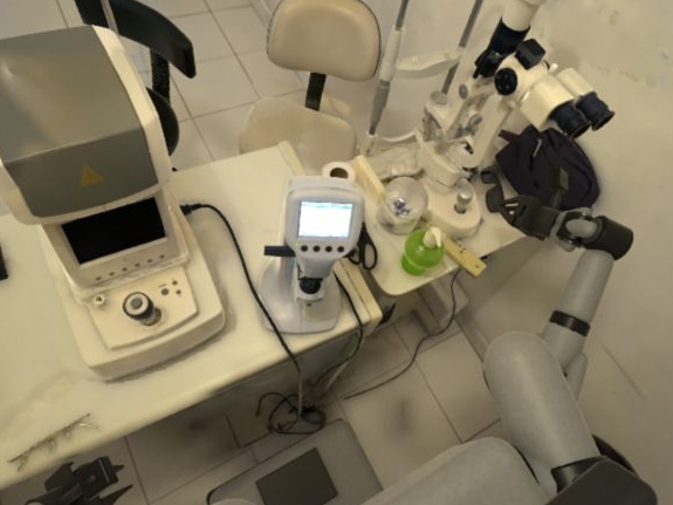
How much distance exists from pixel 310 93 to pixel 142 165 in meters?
1.290

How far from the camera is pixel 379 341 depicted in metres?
1.880

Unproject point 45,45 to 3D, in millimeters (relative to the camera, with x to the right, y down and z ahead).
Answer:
(-384, -274, 641)

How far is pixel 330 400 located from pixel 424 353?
0.416m

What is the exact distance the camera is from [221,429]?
5.406 ft

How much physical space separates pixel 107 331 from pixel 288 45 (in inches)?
44.62

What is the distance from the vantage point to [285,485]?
4.683ft

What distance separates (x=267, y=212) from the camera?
1.108 m

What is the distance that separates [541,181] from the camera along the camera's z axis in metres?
1.200

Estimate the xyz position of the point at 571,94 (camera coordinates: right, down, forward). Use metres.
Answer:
(0.398, -0.267, 0.791)

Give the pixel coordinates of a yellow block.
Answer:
(454, 247)

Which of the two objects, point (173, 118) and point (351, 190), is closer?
point (351, 190)

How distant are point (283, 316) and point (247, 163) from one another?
405 millimetres

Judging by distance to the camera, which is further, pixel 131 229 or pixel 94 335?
pixel 94 335

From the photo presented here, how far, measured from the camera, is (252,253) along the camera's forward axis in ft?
3.463

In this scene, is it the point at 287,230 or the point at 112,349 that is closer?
the point at 287,230

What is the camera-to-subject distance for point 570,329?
2.557ft

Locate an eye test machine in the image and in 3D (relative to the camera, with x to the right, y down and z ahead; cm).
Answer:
(97,205), at (-32.0, -6.3, 65.5)

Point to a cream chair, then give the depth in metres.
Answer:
(314,28), 1.544 metres

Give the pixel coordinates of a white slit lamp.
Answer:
(579, 108)

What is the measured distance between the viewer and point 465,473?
44.0cm
